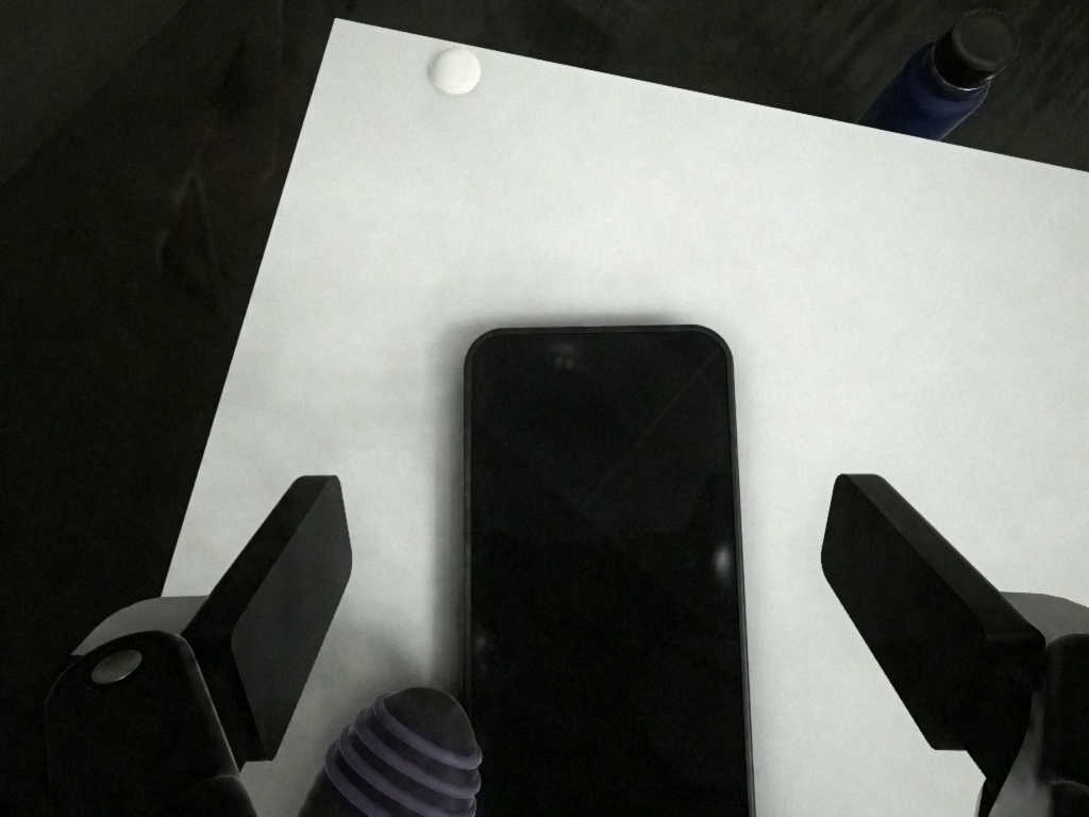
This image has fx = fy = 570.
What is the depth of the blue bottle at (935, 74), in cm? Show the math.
True span ≈ 9.0 cm
Edge pixels: (911, 54), (976, 109)
Apparent span = √((976 − 911)² + (109 − 54)²) = 85 px
Distance = focal length × true span / apparent span = 570 × 9.0 / 85 = 60.4 cm
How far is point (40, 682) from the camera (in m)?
0.061
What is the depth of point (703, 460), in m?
0.140
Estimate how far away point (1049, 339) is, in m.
0.151
